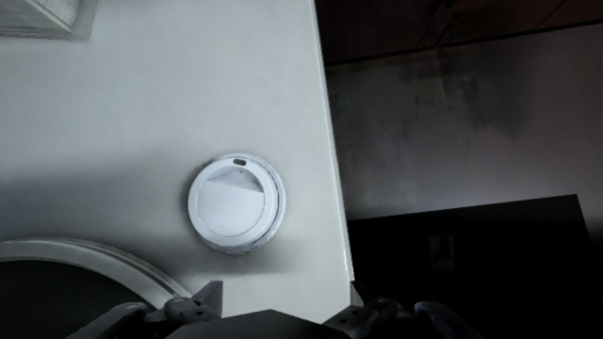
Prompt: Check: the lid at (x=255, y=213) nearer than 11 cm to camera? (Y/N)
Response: N

